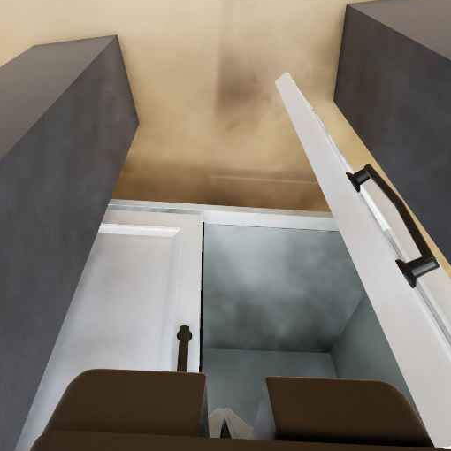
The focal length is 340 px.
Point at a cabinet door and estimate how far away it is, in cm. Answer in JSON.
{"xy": [445, 373], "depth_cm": 13.2}
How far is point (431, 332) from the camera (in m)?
0.145
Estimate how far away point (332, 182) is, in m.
0.241
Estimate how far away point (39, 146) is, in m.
0.299
